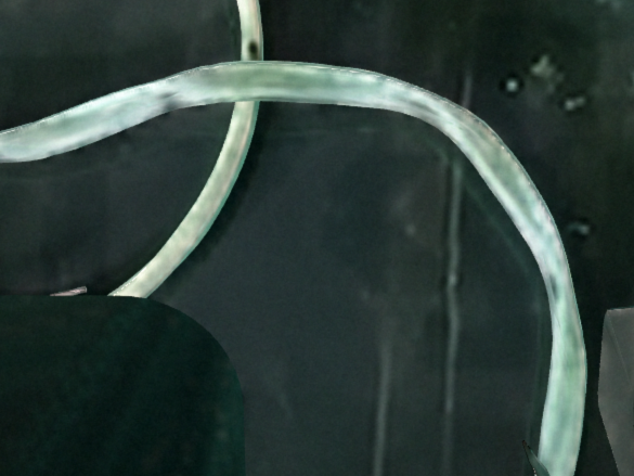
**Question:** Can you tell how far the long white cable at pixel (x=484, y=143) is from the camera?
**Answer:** 18.7 cm.

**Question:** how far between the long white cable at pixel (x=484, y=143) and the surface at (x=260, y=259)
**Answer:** 5.5 cm.

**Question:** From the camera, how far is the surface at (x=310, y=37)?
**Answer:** 19.9 cm.

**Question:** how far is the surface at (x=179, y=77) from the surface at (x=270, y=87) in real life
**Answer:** 1.9 cm.

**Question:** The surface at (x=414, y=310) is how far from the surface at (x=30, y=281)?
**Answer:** 8.5 cm.

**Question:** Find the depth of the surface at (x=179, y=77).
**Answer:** 18.6 cm.

